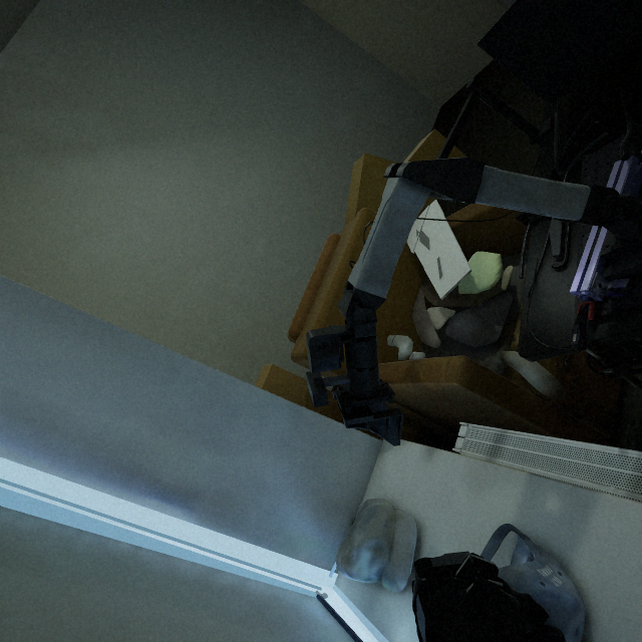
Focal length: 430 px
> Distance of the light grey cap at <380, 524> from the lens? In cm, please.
99
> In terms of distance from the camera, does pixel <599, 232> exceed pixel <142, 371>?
No.
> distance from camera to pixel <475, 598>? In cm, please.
54
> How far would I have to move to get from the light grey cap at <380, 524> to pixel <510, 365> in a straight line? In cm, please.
64
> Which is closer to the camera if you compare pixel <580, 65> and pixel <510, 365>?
pixel <580, 65>
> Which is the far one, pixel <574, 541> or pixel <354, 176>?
pixel <354, 176>
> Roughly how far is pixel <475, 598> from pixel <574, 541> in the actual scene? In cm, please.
21
